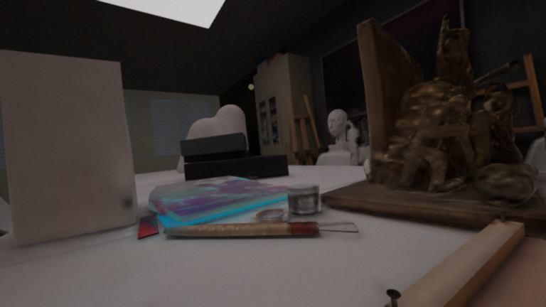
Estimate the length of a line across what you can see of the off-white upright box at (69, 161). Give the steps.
Actual span: about 33.1 cm
Edges: (58, 55), (77, 235)
Span in the image = sqrt((77 - 58)^2 + (235 - 55)^2) = 181 px
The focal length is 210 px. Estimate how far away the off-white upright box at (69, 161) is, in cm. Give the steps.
Depth = focal length * actual span / span in the image = 210 * 33.1 / 181 = 38.4 cm
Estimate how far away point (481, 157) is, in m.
0.38
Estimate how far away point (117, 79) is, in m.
0.42
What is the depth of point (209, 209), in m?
0.41
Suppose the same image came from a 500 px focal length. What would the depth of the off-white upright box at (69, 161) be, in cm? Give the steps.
Depth = focal length * actual span / span in the image = 500 * 33.1 / 181 = 91.4 cm
